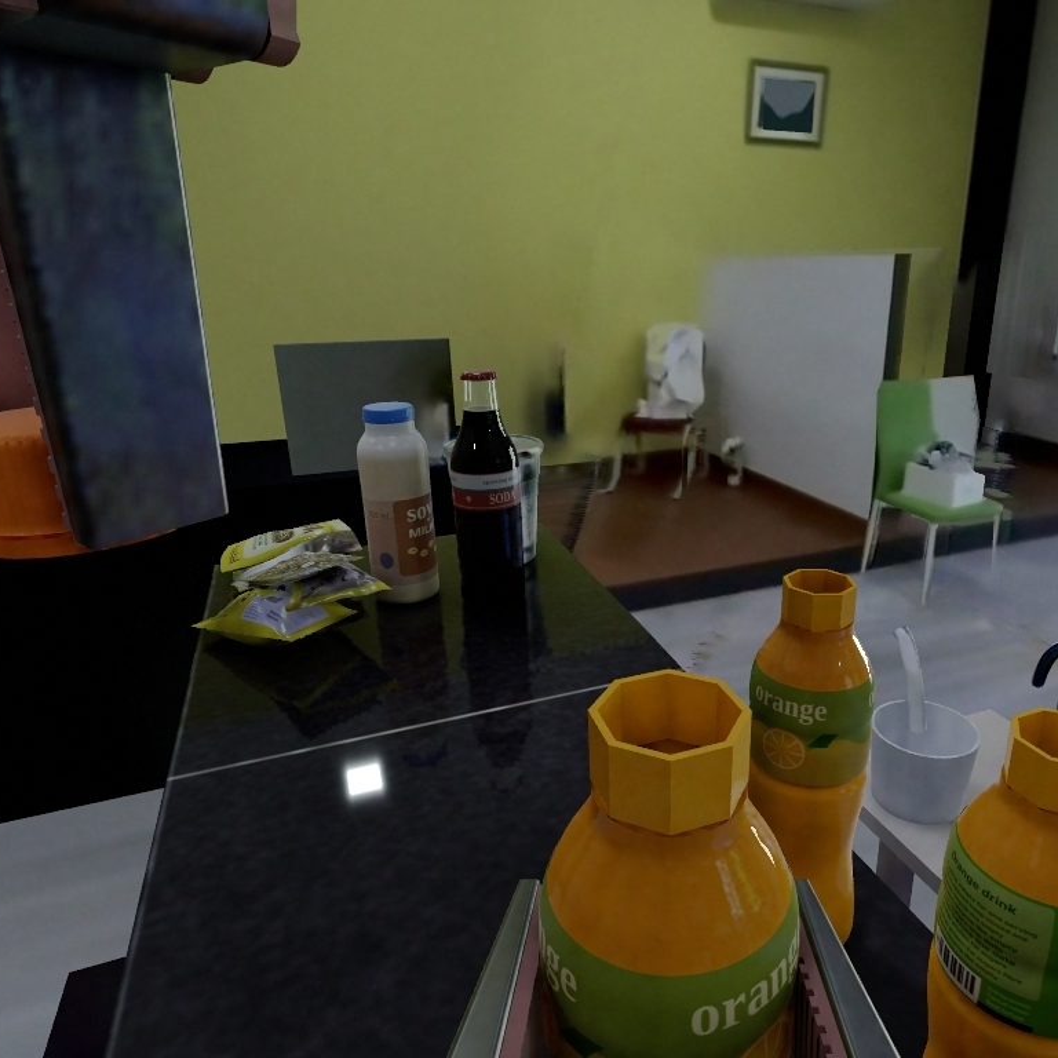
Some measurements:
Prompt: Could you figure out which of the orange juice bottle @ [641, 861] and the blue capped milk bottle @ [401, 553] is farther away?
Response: The blue capped milk bottle.

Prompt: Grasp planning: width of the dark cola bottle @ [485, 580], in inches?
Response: 2.1 inches.

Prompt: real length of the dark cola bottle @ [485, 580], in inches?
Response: 7.3 inches.

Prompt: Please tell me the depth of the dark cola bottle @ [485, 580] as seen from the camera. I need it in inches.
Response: 25.4 inches.

